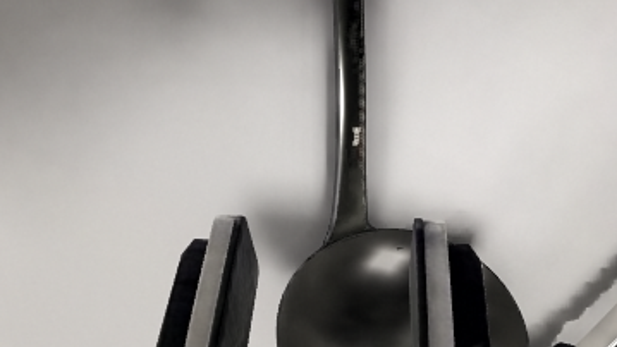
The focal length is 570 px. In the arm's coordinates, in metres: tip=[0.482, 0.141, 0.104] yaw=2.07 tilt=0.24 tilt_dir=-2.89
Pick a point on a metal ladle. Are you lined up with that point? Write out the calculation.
Metal ladle: pixel (339, 320)
Spot straight below the gripper: (332, 104)
Gap right in the picture ≈ -0.001 m
Gap up in the picture ≈ -0.085 m
Picture right, in the arm's axes = (cos(yaw), sin(yaw)) = (cos(2.07), sin(2.07)) = (-0.479, 0.878)
Picture up, in the arm's axes = (-sin(yaw), cos(yaw)) = (-0.878, -0.479)
Move = gap right × picture right + gap up × picture up = -0.001 × (-0.479, 0.878) + (-0.085) × (-0.878, -0.479) = (0.075, 0.040) m
Goal = tip + move = (0.482, 0.141) + (0.075, 0.040) = (0.557, 0.181) m
Length of the move = √(0.075² + 0.040²) = 0.085 m
Lined up (within 0.02 m)? 0.085 ≥ 0.02, so no
